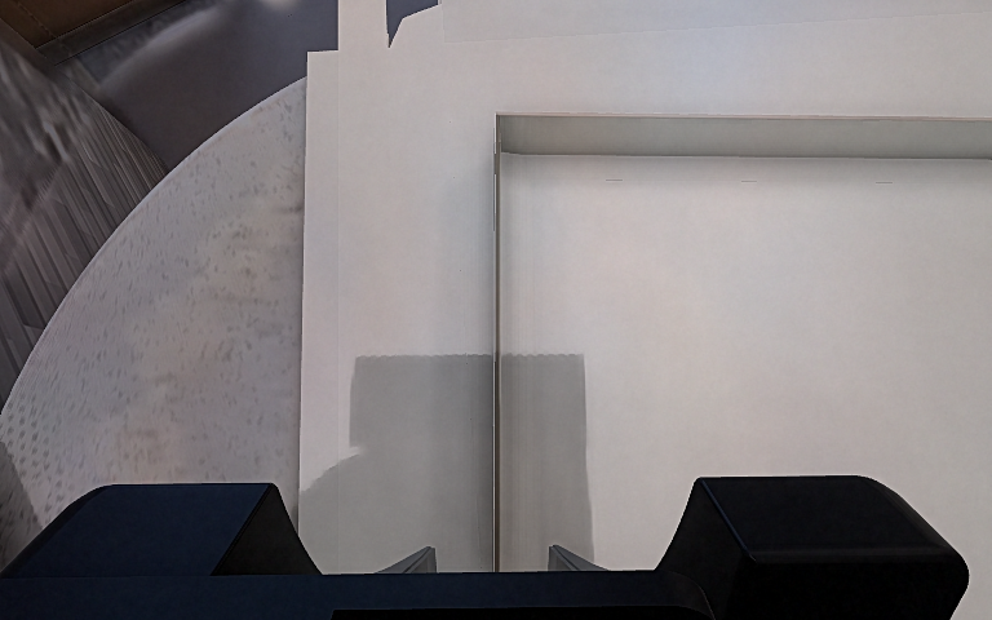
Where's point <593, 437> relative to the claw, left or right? Right
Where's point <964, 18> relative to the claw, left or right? Right
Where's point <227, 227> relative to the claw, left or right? Left
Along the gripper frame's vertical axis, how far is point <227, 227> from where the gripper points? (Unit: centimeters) Up 7.0 cm
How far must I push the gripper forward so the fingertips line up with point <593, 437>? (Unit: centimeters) Approx. 6.1 cm
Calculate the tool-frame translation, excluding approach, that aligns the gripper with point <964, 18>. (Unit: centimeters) Right 26.2 cm, up 16.8 cm
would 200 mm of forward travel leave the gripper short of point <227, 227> Nope
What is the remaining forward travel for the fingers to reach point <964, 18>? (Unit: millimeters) Approx. 204 mm
